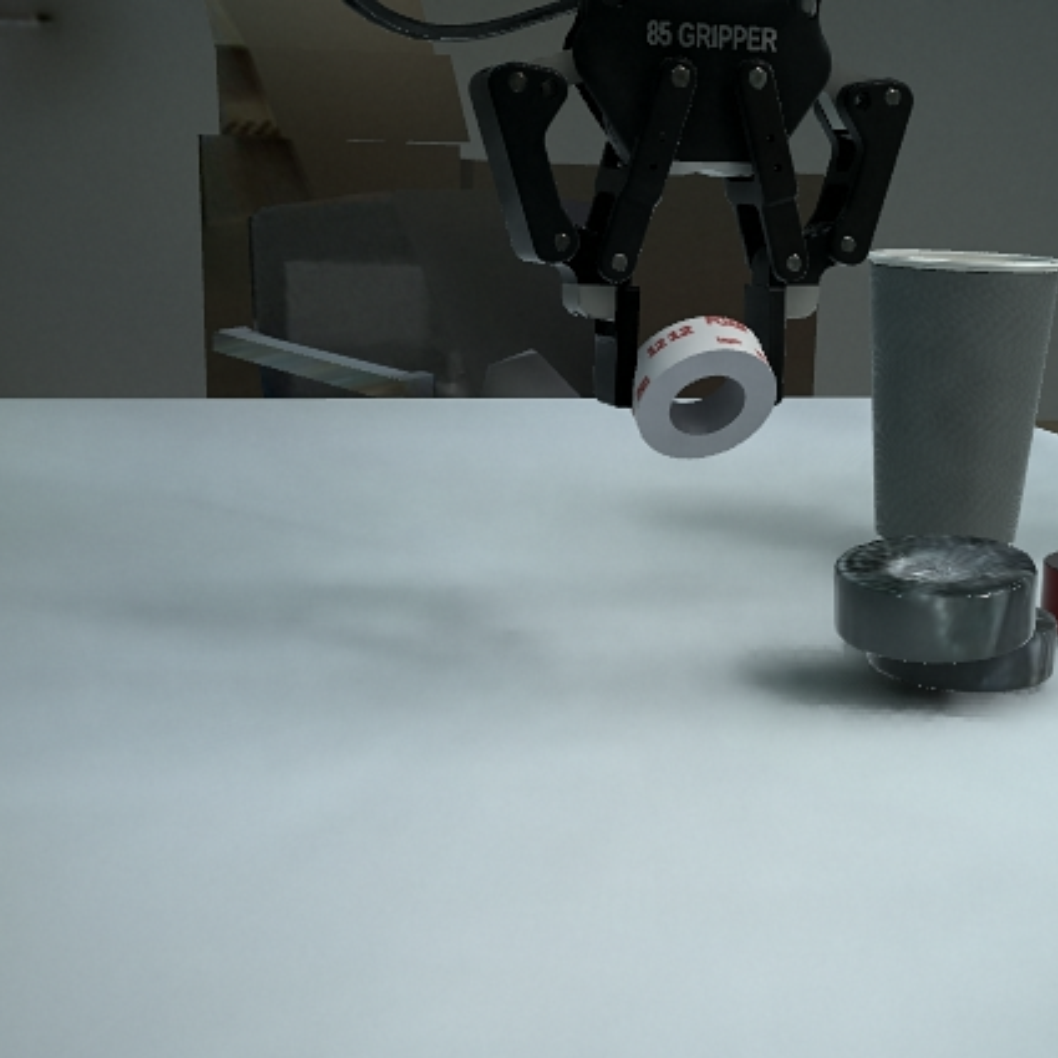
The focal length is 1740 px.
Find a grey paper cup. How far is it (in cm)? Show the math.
Pixel: (949, 307)
Edge pixels: (871, 393), (1038, 400)
Apparent span = √((1038 - 871)² + (400 - 393)²) = 167 px
Real span ≈ 7.3 cm
Depth = focal length · real span / apparent span = 1740 · 7.3 / 167 = 76.1 cm
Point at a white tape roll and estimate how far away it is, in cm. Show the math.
Pixel: (693, 359)
Edge pixels: (635, 419), (763, 355)
Apparent span = √((763 - 635)² + (419 - 355)²) = 143 px
Real span ≈ 4.5 cm
Depth = focal length · real span / apparent span = 1740 · 4.5 / 143 = 54.8 cm
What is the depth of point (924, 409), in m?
0.75
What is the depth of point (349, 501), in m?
0.87
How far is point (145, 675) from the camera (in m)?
0.58
